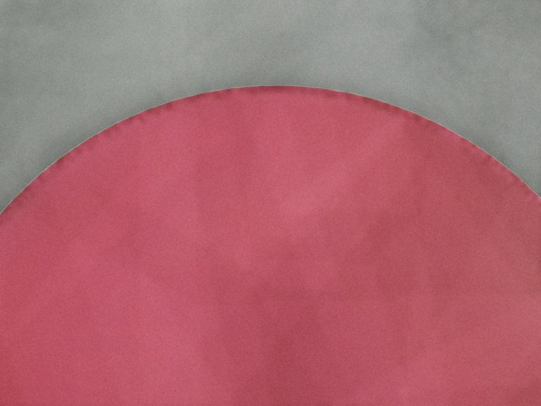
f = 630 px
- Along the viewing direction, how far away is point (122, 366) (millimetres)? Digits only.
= 80
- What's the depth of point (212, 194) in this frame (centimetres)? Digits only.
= 8.9
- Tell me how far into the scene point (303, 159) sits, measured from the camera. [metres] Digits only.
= 0.091
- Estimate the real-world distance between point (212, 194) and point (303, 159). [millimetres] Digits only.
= 14
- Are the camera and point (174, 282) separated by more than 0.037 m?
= yes
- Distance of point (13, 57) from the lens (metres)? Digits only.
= 0.140
